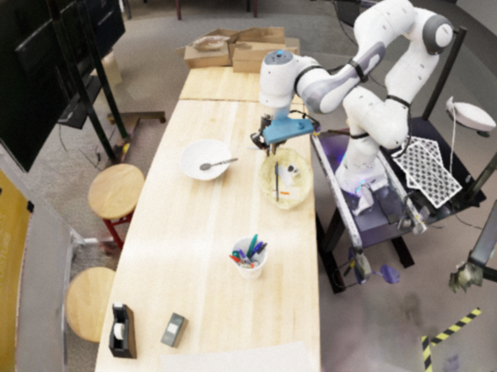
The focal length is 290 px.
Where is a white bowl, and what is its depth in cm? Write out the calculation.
Pixel: (218, 150)
Opposite edges: (179, 159), (228, 159)
Size in pixels = 228 - 179 = 49 px
Real size ~ 16.7 cm
Depth = focal length * real size / size in pixels = 290 * 16.7 / 49 = 98.8 cm
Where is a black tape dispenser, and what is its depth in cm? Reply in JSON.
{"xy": [124, 347], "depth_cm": 52.3}
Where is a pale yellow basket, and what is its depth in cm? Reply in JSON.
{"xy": [287, 155], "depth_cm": 100.8}
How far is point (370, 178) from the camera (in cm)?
105.3
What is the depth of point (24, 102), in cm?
108.2
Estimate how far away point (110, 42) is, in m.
1.974
